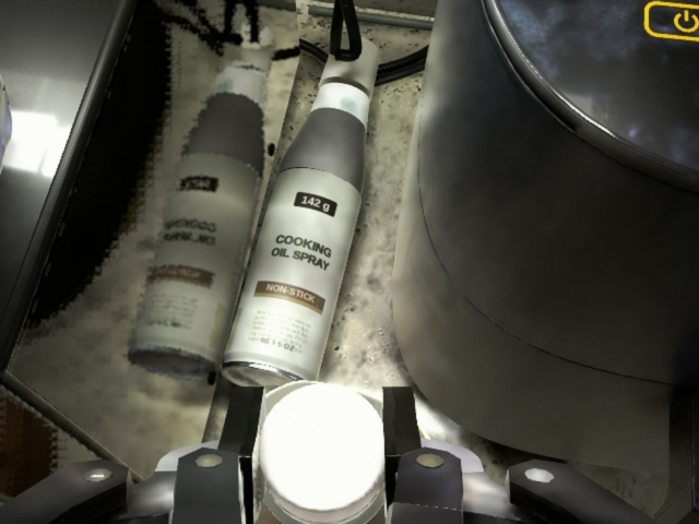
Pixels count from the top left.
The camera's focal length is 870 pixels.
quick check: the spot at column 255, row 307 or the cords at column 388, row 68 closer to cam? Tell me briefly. Looks like the spot at column 255, row 307.
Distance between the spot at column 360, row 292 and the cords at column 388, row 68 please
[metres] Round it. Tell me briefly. Straight line: 0.16 meters.
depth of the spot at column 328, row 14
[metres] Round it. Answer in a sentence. It's roughly 0.59 meters from the lens.
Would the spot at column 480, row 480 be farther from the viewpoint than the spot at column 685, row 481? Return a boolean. false
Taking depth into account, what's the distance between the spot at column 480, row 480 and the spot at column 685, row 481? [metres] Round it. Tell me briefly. 0.19 meters or so.
